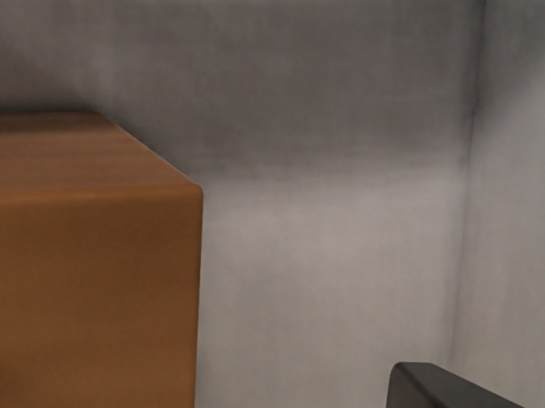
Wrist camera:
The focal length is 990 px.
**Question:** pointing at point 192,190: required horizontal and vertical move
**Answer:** 0.001 m right and 0.022 m up

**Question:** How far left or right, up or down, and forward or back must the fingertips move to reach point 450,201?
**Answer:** 0.051 m right, 0.001 m up and 0.073 m forward

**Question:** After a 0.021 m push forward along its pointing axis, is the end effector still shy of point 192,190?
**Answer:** no

